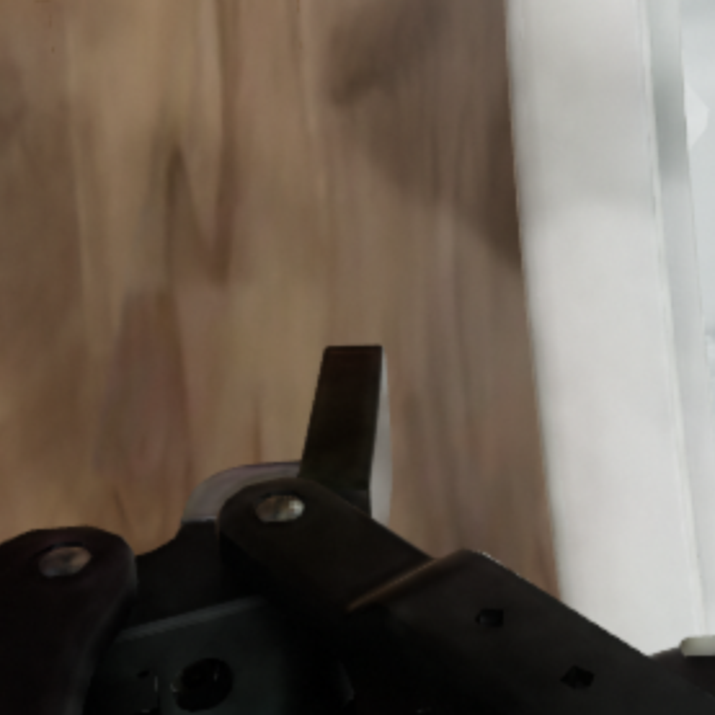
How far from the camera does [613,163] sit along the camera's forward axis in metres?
0.212

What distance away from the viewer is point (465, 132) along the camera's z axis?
774 mm

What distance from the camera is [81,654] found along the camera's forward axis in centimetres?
10.3

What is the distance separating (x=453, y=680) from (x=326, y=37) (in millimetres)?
716

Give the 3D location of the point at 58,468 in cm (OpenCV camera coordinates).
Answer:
(-20.1, 7.3, 85.4)

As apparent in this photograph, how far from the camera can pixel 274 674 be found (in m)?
0.119

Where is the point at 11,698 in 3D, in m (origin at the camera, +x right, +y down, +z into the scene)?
(-0.026, 0.025, 0.097)

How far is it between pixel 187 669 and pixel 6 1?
0.739 m

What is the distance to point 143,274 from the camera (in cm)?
81.5

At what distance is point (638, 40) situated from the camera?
0.673 ft

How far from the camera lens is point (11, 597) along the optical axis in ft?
0.356

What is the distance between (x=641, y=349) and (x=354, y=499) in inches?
4.27

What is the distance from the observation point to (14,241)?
817 millimetres

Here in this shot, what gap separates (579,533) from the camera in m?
0.235

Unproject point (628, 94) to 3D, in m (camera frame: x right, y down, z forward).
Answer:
(0.049, -0.048, 0.208)
